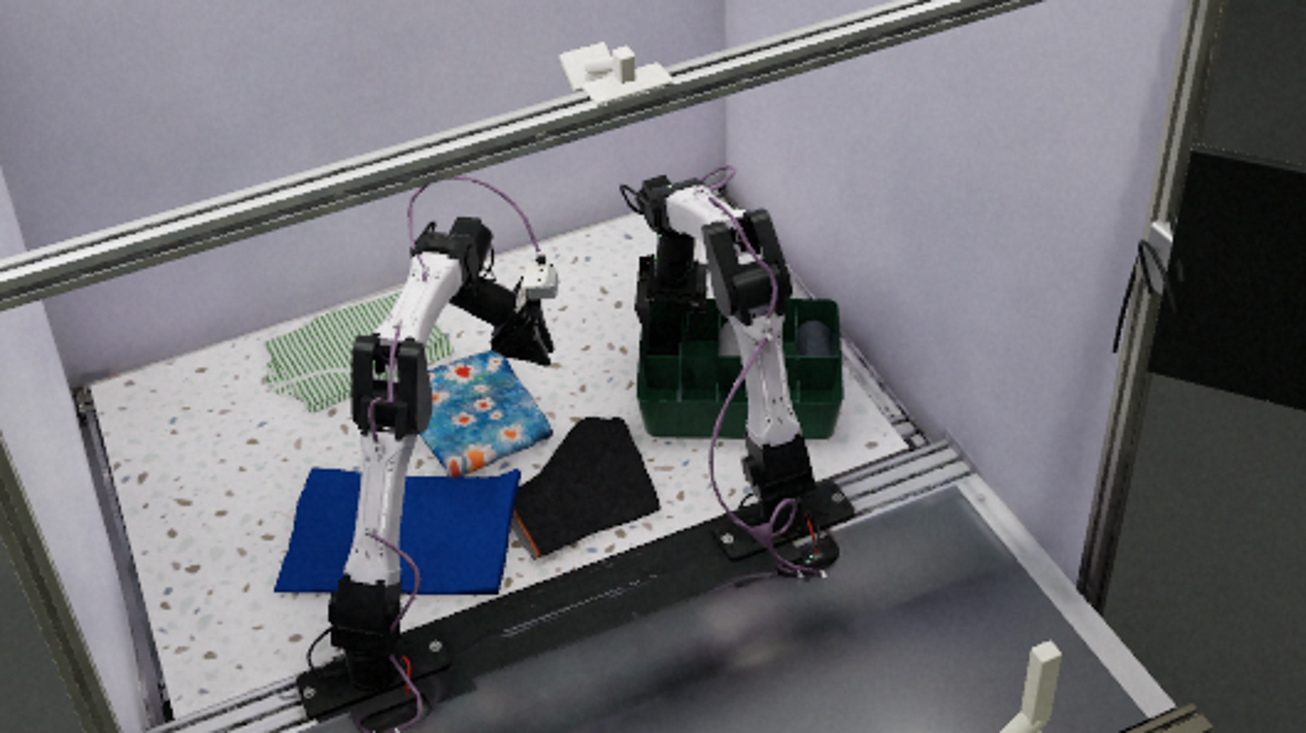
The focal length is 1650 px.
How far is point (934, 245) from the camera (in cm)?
232.7
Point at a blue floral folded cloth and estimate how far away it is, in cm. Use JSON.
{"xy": [472, 425], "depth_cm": 251.9}
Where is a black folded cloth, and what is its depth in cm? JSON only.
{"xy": [591, 489], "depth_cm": 241.7}
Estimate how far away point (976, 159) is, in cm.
215.3
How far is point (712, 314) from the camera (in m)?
2.624
